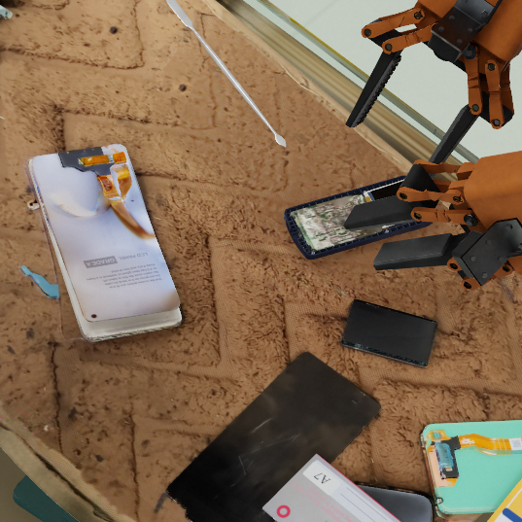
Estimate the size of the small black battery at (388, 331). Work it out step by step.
Real span ≈ 6.7 cm
Edges: (347, 320), (433, 344)
Span in the image = √((433 - 347)² + (344 - 320)²) = 89 px
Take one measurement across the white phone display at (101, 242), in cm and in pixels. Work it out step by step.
Real span ≈ 7.7 cm
Edges: (56, 257), (152, 226)
Span in the image = √((152 - 56)² + (257 - 226)²) = 101 px
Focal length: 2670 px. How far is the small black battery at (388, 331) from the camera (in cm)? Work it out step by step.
Depth = focal length × real span / span in the image = 2670 × 6.7 / 89 = 201.0 cm
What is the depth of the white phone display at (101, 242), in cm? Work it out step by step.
Depth = focal length × real span / span in the image = 2670 × 7.7 / 101 = 203.6 cm
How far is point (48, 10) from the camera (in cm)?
211.2
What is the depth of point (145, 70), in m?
2.10
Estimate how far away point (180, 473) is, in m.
1.89
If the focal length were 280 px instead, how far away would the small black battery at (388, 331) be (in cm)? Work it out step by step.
Depth = focal length × real span / span in the image = 280 × 6.7 / 89 = 21.1 cm
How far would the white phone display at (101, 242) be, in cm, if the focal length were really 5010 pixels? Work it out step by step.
Depth = focal length × real span / span in the image = 5010 × 7.7 / 101 = 382.0 cm
